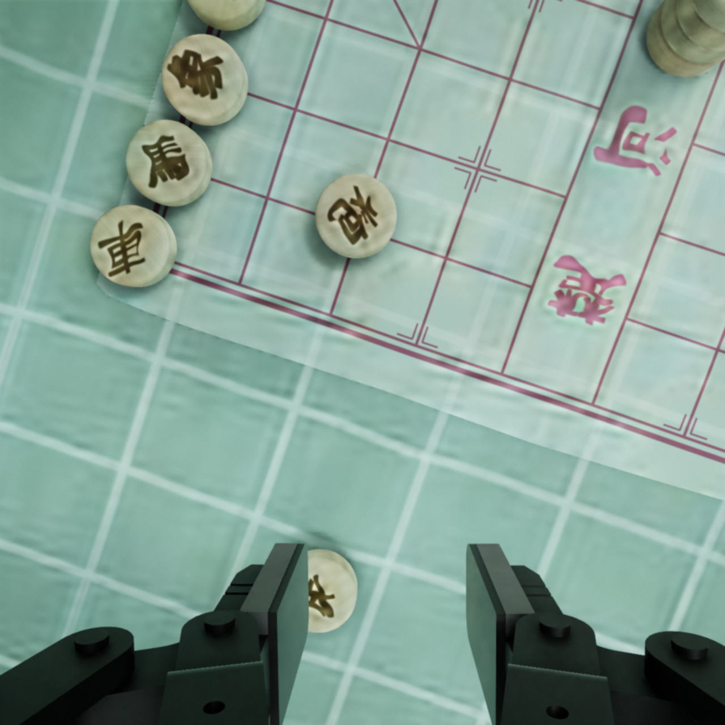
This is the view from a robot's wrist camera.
The camera sees the xiangqi horse @ (160,169) at a depth of 200 mm.
The camera sees the xiangqi chariot @ (148,242) at a depth of 202 mm.
The camera sees the xiangqi cannon @ (359,212) at a depth of 199 mm.
The camera sees pixel (158,237) at a depth of 201 mm.
